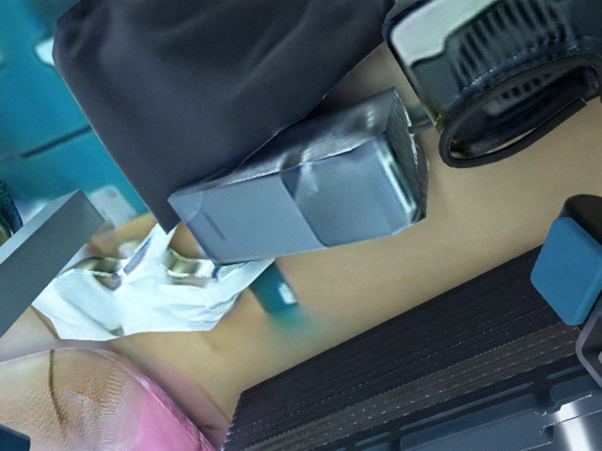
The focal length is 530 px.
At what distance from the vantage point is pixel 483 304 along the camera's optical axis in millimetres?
310

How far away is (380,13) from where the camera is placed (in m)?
0.23

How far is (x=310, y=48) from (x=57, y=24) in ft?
0.43

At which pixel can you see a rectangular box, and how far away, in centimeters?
[243,219], 28.2 centimeters

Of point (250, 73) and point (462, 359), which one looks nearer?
point (250, 73)

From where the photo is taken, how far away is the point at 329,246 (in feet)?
0.89

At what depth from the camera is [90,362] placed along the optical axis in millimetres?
417

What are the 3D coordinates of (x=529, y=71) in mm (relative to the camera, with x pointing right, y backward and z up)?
(88, -204, 59)

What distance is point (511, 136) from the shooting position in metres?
0.23

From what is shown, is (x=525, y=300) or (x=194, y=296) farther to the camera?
(x=194, y=296)

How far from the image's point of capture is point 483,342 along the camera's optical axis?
288 mm

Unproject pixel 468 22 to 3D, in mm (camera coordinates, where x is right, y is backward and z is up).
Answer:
(66, -206, 80)

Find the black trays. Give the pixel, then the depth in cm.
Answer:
(482, 346), 28.6 cm

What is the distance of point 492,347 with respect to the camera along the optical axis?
282mm

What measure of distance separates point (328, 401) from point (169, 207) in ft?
0.54

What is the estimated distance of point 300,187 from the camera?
10.01 inches

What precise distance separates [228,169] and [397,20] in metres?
0.12

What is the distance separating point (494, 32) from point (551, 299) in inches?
4.79

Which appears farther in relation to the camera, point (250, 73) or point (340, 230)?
point (340, 230)
